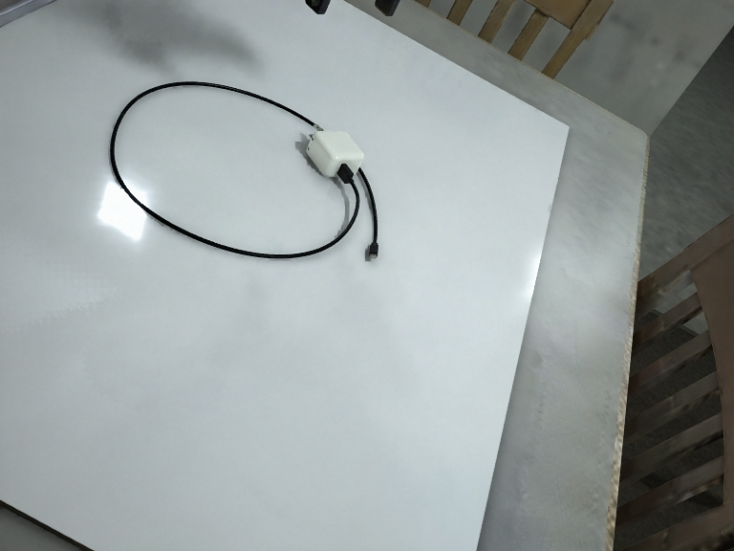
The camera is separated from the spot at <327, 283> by 0.743 meters.
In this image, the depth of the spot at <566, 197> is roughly 1.053 meters.
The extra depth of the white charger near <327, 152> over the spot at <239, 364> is 0.212 meters.
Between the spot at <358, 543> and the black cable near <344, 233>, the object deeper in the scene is the black cable near <344, 233>.
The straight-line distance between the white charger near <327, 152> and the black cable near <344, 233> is 0.103 meters.
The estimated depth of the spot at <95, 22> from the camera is 0.885 meters.
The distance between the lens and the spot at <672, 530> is 0.730 meters.
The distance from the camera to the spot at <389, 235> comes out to 0.833 meters.
